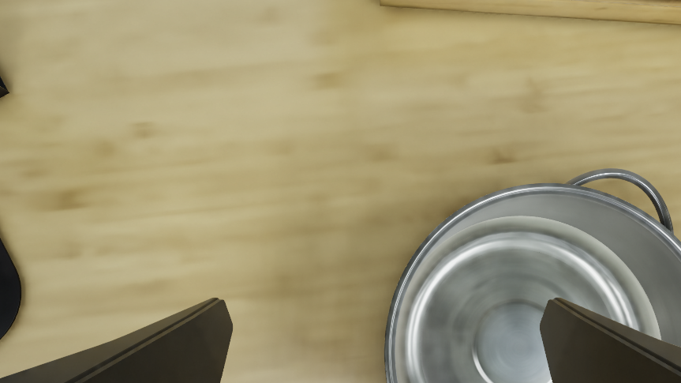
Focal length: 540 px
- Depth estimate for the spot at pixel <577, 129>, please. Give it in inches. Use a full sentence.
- The range from the camera to the spot at pixel <577, 129> is 10.0 in.
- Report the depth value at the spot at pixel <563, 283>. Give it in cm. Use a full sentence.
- The spot at pixel <563, 283> is at a depth of 23.4 cm.
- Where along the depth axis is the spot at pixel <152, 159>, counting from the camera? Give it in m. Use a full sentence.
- From where the picture was taken, the spot at pixel <152, 159> is about 0.264 m away.
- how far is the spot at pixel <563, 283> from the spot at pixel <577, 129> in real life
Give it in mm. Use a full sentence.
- Measured point to point, the spot at pixel <577, 129> and the spot at pixel <563, 283> are 75 mm apart.
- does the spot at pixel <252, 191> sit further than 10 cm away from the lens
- Yes
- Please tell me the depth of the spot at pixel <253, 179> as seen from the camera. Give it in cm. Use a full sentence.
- The spot at pixel <253, 179> appears at a camera distance of 25.8 cm.
